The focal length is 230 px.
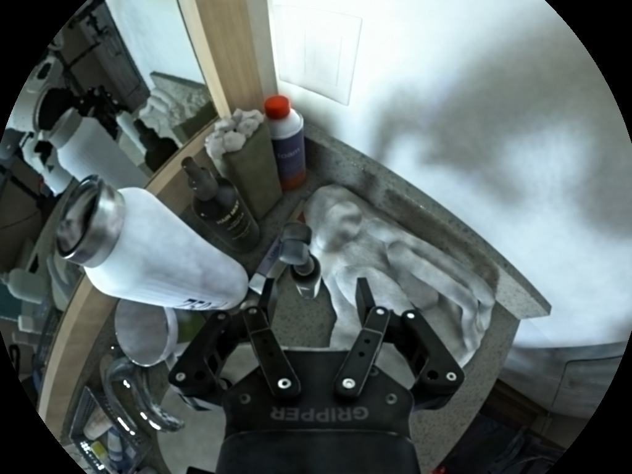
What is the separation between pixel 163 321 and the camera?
270 millimetres

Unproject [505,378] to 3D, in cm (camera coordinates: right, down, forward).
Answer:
(110.0, 82.1, 80.0)

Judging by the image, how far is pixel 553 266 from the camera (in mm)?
178

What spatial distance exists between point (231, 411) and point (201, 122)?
0.894ft

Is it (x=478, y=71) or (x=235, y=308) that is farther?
(x=235, y=308)

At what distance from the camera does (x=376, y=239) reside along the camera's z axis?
31.7 cm

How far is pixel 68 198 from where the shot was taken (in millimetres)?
74

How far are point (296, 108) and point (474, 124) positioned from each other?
0.243 meters

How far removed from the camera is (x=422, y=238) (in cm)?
32.2

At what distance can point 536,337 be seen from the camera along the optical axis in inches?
11.39

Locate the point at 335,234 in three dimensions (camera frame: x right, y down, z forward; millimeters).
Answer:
(26, -3, 298)

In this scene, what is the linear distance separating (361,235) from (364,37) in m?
0.250

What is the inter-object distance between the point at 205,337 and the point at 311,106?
0.978 feet

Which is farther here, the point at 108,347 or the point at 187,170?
the point at 108,347

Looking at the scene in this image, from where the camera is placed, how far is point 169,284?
12.5cm

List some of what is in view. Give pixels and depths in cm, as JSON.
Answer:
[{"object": "dark bottle", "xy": [236, 229], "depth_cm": 25.6}, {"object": "white tall bottle", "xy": [92, 215], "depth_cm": 6.9}, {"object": "electric toothbrush", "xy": [295, 255], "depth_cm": 8.9}, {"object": "chrome tap", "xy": [116, 358], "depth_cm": 18.7}]

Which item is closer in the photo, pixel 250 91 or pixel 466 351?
pixel 250 91

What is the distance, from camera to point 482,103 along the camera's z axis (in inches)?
5.29
